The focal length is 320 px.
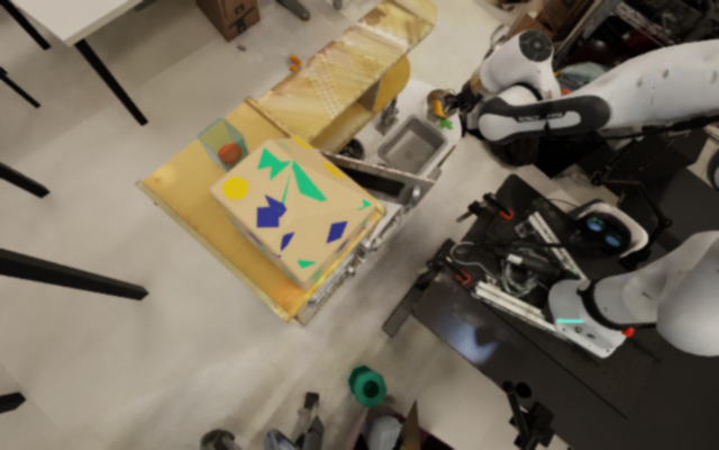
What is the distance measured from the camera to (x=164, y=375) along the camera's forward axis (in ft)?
4.53

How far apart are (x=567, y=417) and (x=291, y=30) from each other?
2.34 m

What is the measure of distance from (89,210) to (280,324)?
1.06m

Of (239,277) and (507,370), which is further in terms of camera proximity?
(507,370)

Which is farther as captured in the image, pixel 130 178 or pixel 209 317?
pixel 130 178

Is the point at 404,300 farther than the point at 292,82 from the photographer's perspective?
Yes

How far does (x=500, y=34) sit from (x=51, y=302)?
3034mm

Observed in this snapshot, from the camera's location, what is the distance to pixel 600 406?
89.3cm

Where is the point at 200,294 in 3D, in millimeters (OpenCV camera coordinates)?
(-737, 320, 1500)

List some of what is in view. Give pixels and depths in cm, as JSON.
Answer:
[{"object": "green flared spool", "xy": [367, 388], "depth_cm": 134.6}, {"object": "headset", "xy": [601, 219], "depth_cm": 95.6}, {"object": "grey cable", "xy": [507, 272], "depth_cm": 94.8}]

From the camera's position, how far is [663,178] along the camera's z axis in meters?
1.78

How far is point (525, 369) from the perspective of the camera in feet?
2.94

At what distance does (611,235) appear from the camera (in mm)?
953

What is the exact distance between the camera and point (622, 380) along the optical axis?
0.91m

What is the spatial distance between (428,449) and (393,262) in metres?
0.82

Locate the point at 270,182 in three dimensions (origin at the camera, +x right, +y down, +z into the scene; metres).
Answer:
(-0.125, -0.059, 0.452)

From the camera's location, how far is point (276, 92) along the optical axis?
735 mm

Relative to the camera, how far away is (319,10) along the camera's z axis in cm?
214.5
